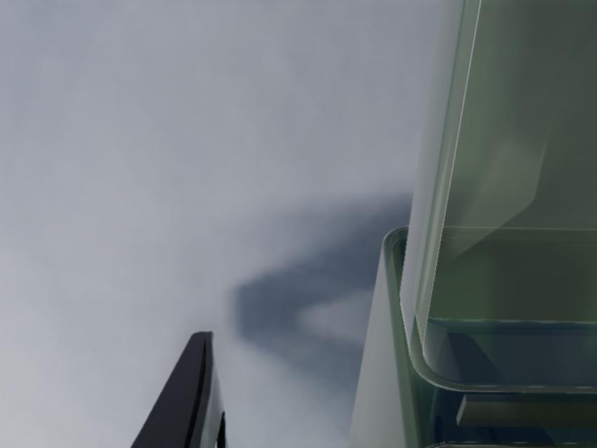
The camera sees point column 134, row 406 at a depth of 5.6 inches.
A string stretched from point column 375, row 101 to point column 327, row 89 would measure 0.3 inches.
The estimated depth of point column 401, row 100 from the camera is 3.8 inches.
Point column 127, row 128 appears at a camera distance of 3.9 inches.
